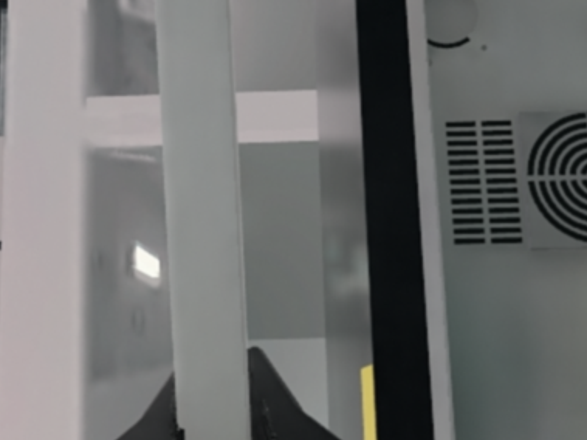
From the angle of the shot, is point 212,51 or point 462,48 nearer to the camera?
point 212,51

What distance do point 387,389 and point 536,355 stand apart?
0.819 ft

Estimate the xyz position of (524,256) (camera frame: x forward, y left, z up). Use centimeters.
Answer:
(55.5, -15.3, -2.4)

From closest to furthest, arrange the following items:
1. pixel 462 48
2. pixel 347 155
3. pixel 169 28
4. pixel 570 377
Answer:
pixel 169 28 → pixel 347 155 → pixel 570 377 → pixel 462 48

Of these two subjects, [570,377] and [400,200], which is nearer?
[400,200]

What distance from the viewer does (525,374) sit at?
53.9cm

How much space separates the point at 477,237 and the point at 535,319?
64mm

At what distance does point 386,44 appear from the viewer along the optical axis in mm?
354

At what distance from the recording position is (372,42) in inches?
13.94

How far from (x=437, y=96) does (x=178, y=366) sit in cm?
49.7

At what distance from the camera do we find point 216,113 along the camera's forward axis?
103 millimetres

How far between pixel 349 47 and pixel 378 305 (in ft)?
0.437

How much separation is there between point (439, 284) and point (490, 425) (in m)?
0.234

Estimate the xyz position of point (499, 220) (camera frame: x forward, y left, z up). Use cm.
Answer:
(56.0, -13.8, 0.0)

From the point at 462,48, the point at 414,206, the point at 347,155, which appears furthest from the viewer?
the point at 462,48

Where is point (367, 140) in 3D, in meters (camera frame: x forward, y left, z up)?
(0.345, -0.031, 0.033)

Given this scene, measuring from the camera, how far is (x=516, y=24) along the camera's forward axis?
1.937 feet

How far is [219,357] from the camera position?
0.347 feet

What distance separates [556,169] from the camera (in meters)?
0.561

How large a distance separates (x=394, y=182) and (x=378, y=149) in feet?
0.050

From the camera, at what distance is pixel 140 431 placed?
0.343ft

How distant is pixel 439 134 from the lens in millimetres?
572

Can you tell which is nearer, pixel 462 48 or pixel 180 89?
pixel 180 89
